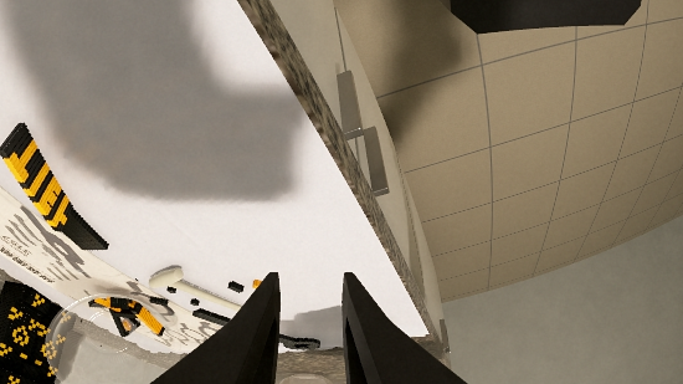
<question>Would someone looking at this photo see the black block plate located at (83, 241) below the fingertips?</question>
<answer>No.</answer>
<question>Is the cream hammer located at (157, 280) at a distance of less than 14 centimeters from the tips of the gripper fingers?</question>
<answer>No.</answer>
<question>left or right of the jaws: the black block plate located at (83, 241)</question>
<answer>Left.</answer>
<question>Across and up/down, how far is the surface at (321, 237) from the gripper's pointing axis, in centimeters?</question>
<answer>Right by 0.6 centimeters / down by 5.0 centimeters.</answer>
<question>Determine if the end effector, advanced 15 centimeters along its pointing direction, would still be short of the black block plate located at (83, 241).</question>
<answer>No.</answer>
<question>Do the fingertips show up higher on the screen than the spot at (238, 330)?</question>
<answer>Yes.</answer>
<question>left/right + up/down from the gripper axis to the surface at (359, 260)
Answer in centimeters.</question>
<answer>Right by 3.5 centimeters / down by 7.9 centimeters.</answer>
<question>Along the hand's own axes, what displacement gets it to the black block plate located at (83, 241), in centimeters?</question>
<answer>Left by 18.2 centimeters / down by 6.4 centimeters / forward by 9.3 centimeters.</answer>
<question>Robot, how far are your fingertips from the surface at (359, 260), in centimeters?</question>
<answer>Approximately 13.4 centimeters.</answer>
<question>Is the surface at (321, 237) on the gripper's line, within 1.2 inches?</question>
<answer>No.</answer>
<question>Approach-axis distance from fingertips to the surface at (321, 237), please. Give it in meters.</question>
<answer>Approximately 0.093 meters.</answer>
